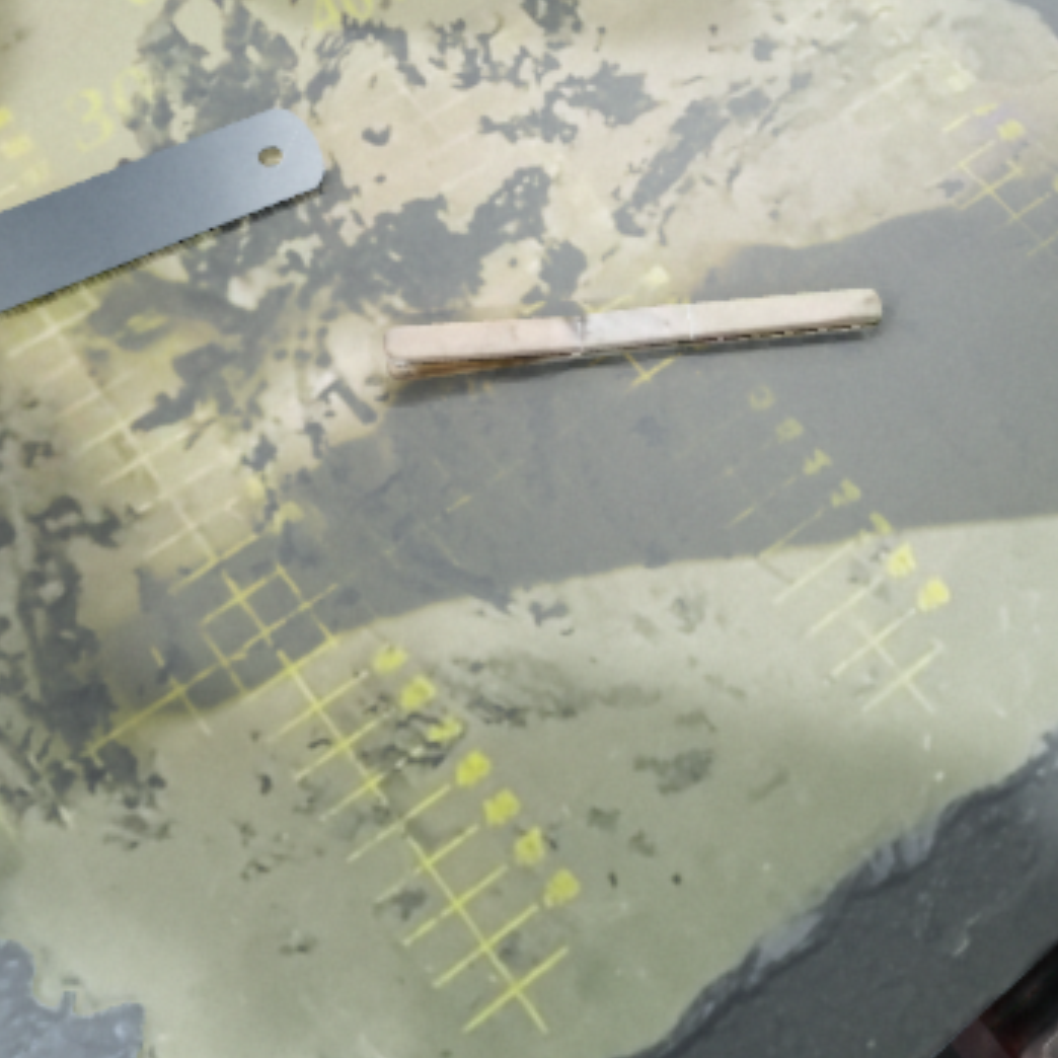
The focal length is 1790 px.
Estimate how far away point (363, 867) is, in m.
0.35
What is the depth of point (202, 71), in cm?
44.5
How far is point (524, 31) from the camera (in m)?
0.46
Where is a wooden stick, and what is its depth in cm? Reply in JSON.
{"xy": [475, 354], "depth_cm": 40.4}
